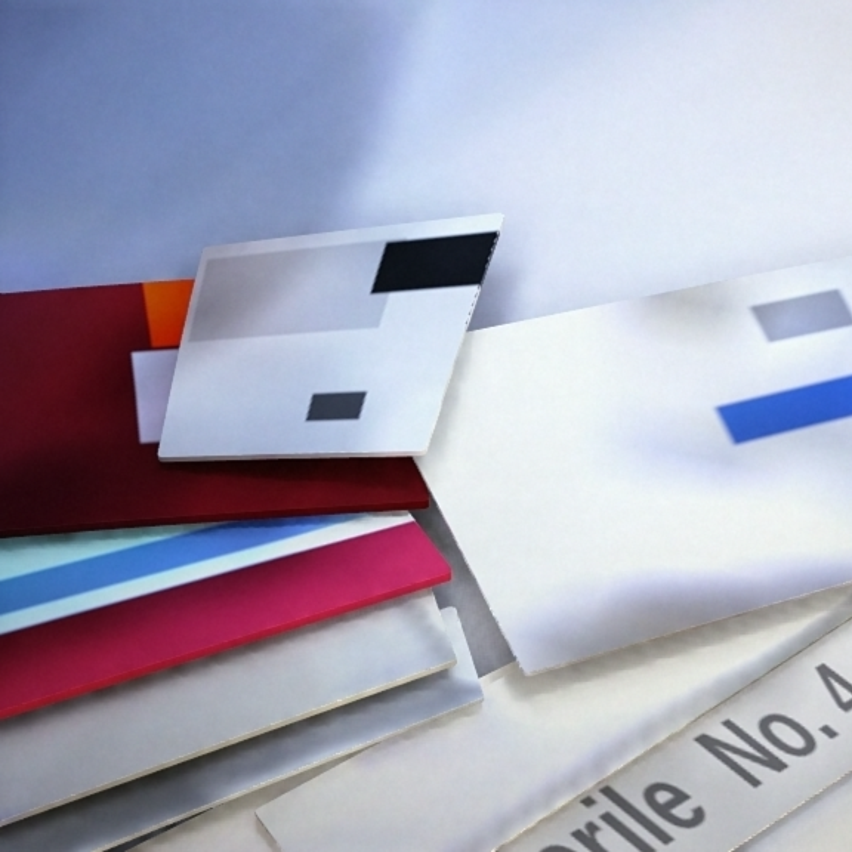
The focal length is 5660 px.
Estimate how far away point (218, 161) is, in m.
0.801
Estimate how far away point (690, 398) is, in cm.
75.9
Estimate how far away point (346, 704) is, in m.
0.723
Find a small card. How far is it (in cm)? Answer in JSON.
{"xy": [249, 388], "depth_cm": 75.7}
